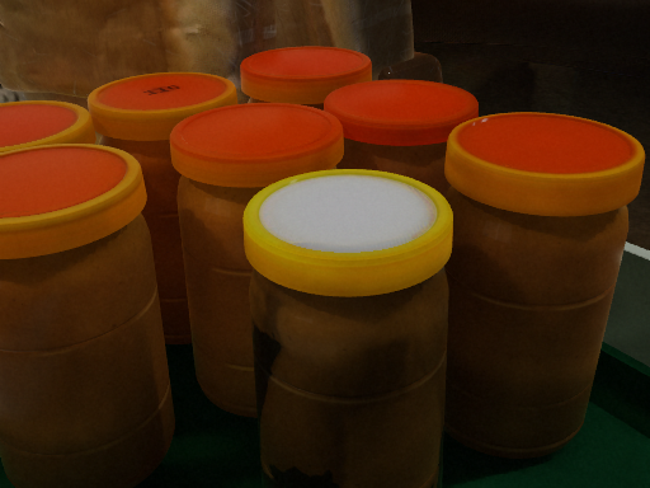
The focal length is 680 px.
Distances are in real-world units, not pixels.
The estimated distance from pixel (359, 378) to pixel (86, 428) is 11.7 centimeters.
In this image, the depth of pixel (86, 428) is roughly 26.3 centimeters.
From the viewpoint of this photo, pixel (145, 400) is 27.8 centimeters away.
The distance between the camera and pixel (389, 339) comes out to 21.1 centimeters.
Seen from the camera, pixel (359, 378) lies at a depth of 21.5 centimeters.
